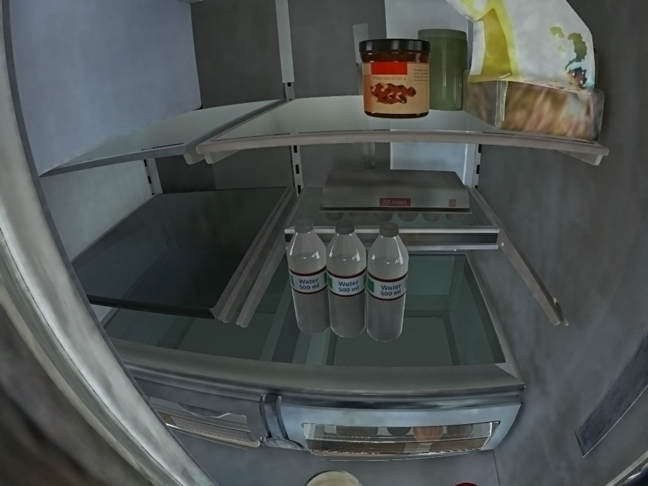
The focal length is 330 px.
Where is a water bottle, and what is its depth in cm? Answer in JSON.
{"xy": [393, 251], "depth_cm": 46.4}
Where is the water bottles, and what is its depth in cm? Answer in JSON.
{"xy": [344, 282], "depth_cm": 49.8}
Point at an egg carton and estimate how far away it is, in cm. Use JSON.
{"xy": [373, 190], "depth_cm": 52.0}
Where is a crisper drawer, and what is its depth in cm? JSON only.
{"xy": [443, 428], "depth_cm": 47.3}
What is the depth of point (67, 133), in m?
0.317
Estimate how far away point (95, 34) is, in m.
0.326
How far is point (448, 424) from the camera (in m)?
0.442
